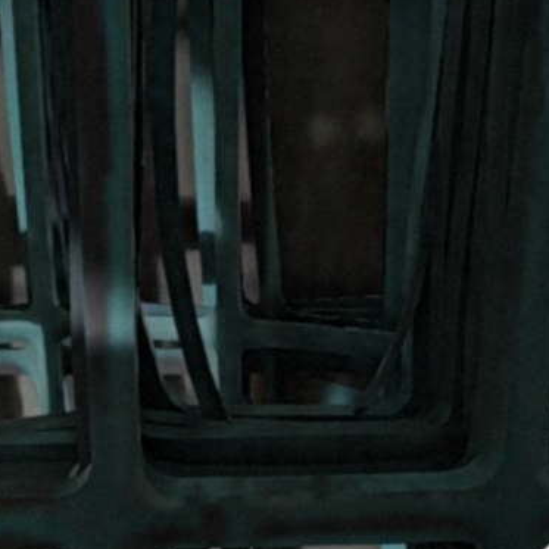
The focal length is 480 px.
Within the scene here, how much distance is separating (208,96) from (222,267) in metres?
0.041

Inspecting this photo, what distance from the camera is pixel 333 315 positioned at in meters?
0.123

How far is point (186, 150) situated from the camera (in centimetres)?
14.1

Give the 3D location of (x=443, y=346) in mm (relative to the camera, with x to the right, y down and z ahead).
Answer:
(22, 10, 62)

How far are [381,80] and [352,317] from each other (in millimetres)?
67

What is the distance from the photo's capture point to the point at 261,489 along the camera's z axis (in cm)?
5.1

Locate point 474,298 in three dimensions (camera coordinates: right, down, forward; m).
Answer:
(0.024, 0.003, 0.058)

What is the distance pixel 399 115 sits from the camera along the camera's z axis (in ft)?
0.378

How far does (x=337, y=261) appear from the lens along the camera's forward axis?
0.463 feet

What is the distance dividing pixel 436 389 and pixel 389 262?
0.055 m

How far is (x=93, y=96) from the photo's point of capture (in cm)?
4.6

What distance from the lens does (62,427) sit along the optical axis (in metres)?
0.063

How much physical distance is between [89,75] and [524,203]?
0.143 ft

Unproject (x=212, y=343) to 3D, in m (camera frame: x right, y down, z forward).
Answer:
(-0.014, 0.017, 0.113)

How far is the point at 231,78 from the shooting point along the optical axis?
107mm

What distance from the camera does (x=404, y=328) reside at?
6.4cm
